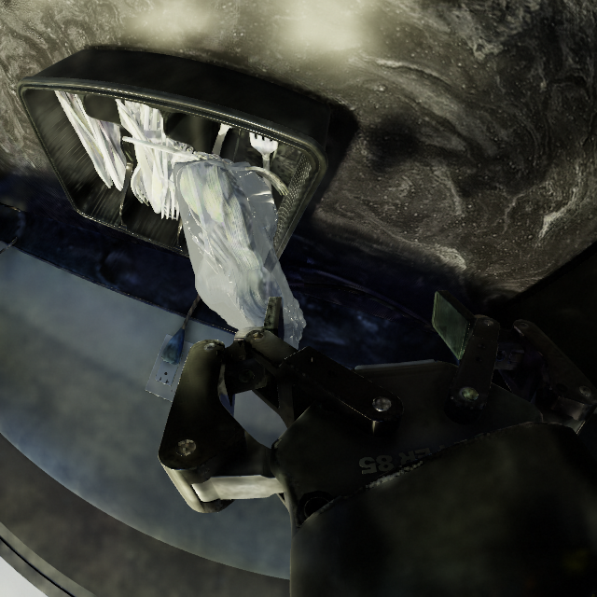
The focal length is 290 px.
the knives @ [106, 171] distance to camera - 303 mm
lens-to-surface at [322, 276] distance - 461 mm
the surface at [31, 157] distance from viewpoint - 333 mm
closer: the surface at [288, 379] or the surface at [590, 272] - the surface at [288, 379]
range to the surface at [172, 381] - 459 mm
